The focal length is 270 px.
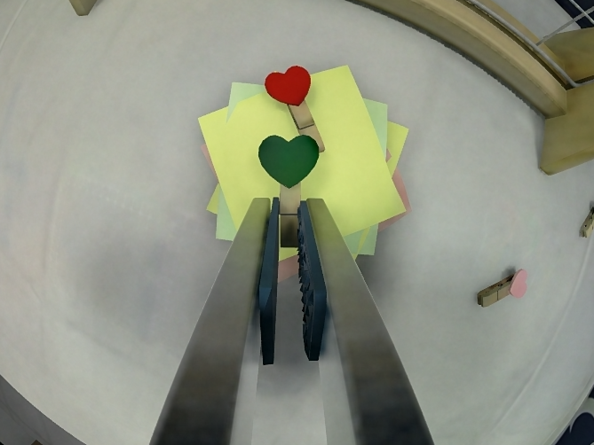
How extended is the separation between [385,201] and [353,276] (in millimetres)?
84

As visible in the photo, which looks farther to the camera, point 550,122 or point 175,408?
point 550,122

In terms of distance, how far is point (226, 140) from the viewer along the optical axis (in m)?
0.12

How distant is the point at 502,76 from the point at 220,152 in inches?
7.00

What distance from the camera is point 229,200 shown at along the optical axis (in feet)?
0.39

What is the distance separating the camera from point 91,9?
113mm

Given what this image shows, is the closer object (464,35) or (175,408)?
(175,408)

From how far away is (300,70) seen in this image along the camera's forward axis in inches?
4.08

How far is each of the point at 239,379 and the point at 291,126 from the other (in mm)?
111

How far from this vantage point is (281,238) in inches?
3.58

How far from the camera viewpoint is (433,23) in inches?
4.34

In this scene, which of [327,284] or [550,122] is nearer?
[327,284]

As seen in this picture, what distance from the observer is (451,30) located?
0.356 ft

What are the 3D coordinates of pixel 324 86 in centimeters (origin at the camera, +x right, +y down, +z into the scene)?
(1.3, -6.4, 11.5)

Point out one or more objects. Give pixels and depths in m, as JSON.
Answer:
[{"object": "green sticky note", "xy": [381, 117], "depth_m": 0.120}, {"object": "pink heart clothespin clip", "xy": [492, 295], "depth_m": 0.129}, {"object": "red heart clothespin clip", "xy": [288, 92], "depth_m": 0.104}, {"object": "yellow sticky note", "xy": [399, 137], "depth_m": 0.122}, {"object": "white wire grid panel", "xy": [487, 10], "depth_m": 0.093}, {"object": "green heart clothespin clip", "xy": [290, 170], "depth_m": 0.088}]

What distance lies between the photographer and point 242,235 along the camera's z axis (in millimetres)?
62

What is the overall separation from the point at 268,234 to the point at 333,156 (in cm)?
7.0

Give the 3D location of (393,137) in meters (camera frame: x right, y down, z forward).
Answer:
(0.048, -0.042, 0.123)
